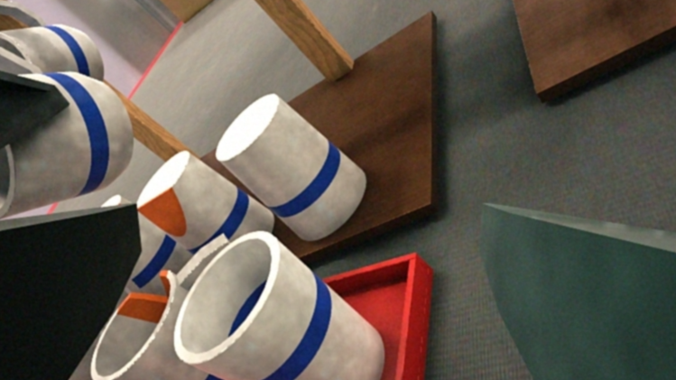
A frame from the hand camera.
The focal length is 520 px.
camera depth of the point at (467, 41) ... 32.4 cm.
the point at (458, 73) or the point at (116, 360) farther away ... The point at (458, 73).
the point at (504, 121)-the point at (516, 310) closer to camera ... The point at (516, 310).
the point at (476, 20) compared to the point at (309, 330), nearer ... The point at (309, 330).
